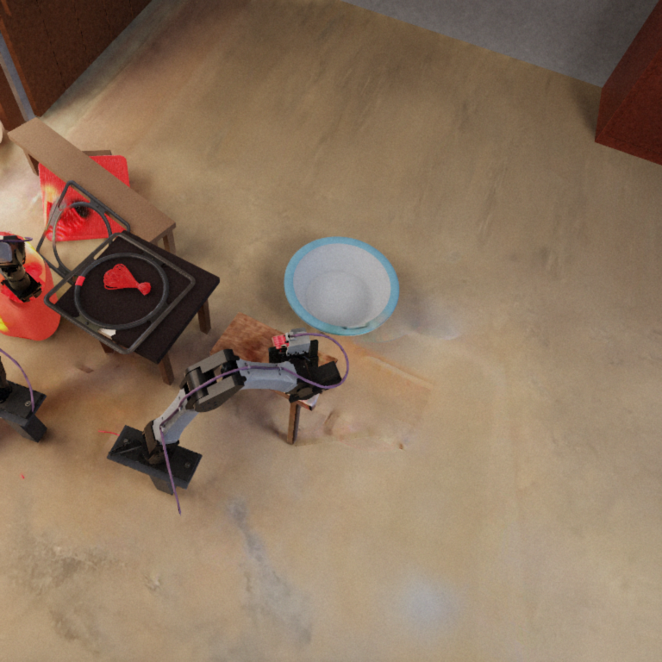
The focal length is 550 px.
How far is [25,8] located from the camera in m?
2.09

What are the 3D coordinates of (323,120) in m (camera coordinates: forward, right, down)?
(2.614, -0.035, -0.996)

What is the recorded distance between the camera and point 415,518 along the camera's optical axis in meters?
1.78

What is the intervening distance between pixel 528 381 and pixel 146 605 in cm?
148.4

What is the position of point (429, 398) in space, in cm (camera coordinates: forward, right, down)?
(199.1, 35.5, 24.3)

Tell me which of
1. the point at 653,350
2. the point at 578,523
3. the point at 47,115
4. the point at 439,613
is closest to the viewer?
the point at 439,613

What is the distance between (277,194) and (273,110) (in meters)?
0.52

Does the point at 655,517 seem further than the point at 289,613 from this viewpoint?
Yes

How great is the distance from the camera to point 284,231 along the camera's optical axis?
2.27m

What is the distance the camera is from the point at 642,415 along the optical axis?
2.07 meters

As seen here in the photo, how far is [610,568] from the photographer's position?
5.869 ft

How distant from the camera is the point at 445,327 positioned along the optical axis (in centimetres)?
214.0

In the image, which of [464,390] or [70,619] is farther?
[464,390]

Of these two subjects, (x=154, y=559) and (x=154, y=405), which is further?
(x=154, y=405)

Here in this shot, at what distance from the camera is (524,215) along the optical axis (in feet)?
8.14

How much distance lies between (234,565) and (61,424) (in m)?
0.72

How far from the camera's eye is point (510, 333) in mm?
2166

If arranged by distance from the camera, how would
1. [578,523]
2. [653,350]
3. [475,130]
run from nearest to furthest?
[578,523], [653,350], [475,130]

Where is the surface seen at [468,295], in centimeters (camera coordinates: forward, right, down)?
(222.6, 55.3, -14.4)

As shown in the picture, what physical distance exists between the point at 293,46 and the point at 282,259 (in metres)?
1.35

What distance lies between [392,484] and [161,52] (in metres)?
2.31

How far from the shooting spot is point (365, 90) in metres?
2.76

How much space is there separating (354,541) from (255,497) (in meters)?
0.34
